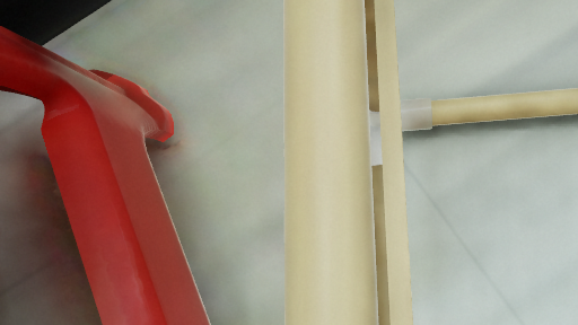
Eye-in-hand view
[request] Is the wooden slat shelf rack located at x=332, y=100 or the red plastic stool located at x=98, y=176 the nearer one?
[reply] the wooden slat shelf rack
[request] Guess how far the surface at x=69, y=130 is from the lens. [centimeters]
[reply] approximately 35.9 centimeters
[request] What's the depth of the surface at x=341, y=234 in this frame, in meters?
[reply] approximately 0.121 meters
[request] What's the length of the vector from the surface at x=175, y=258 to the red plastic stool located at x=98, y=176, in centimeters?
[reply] approximately 6.5 centimeters
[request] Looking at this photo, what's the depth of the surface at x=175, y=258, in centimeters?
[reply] approximately 37.9 centimeters
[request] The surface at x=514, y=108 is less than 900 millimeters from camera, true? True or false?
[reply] true
